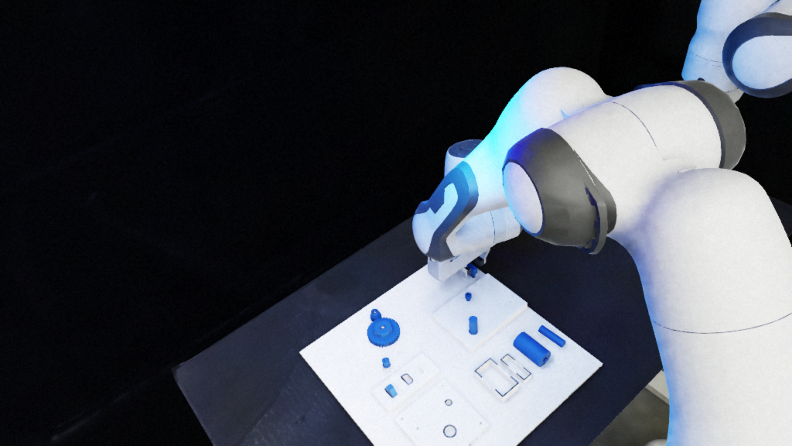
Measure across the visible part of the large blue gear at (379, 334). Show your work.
True span ≈ 6.2 cm
Edge pixels: (368, 340), (398, 325)
Span in pixels = √((398 − 368)² + (340 − 325)²) = 34 px
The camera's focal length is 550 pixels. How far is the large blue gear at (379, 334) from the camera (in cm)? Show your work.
Distance = focal length × true span ÷ span in pixels = 550 × 6.2 ÷ 34 = 100.3 cm
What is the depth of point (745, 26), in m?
0.66
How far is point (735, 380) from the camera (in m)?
0.40
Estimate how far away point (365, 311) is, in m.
1.08
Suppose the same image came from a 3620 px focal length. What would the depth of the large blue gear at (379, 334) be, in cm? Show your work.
Distance = focal length × true span ÷ span in pixels = 3620 × 6.2 ÷ 34 = 660.1 cm
